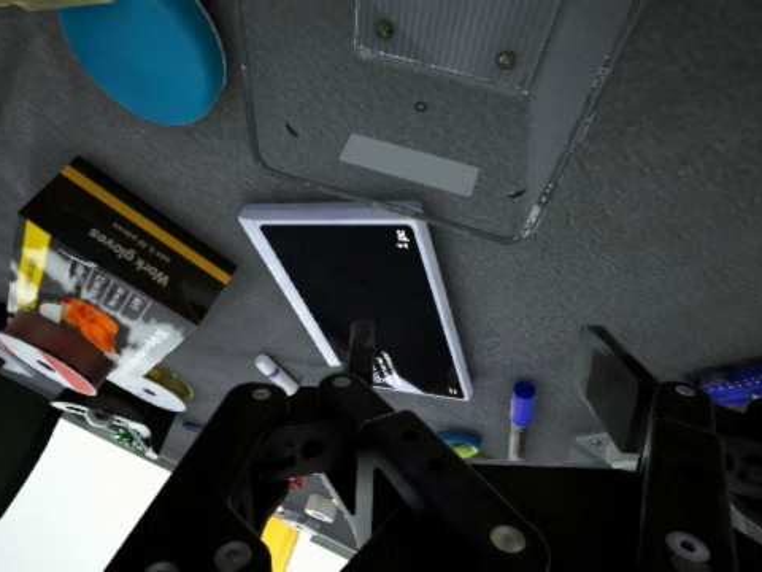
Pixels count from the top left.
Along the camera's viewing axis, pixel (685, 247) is 0.241 m out.
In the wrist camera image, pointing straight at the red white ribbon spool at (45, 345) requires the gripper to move down.
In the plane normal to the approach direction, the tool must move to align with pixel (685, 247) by 0.115 m right and 0.013 m up.
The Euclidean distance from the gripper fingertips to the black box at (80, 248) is 0.274 m.
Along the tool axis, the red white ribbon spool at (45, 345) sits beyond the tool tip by 0.211 m.
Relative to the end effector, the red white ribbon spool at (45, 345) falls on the left.
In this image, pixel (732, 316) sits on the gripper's right.
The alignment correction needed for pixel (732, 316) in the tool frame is 0.155 m right and 0.029 m down.
